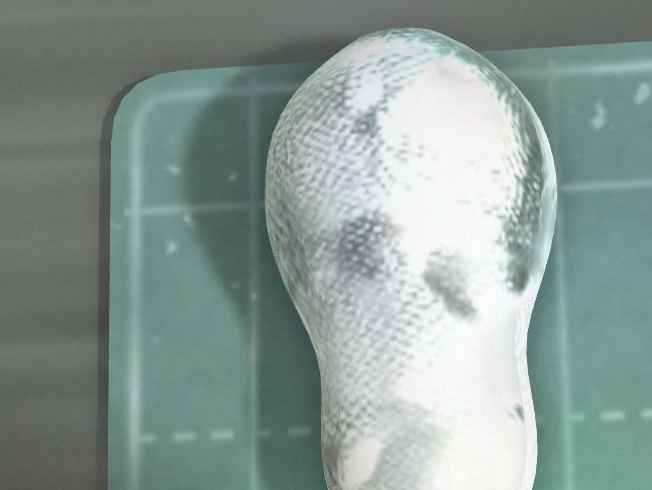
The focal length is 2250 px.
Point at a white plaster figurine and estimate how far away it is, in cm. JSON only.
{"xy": [423, 160], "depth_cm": 33.4}
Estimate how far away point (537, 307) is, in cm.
35.9
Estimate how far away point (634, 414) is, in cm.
35.2
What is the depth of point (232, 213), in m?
0.367
